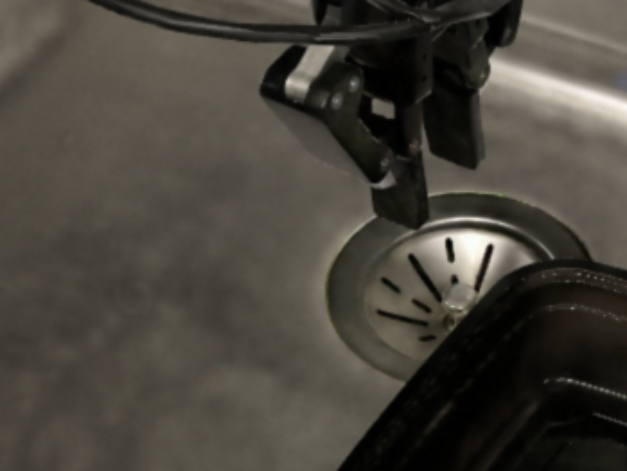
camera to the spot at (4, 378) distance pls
86.4 cm
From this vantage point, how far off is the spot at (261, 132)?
96.1 cm
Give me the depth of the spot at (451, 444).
79.7 cm
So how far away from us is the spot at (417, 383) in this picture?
78.2 cm
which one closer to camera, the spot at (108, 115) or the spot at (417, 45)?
the spot at (417, 45)
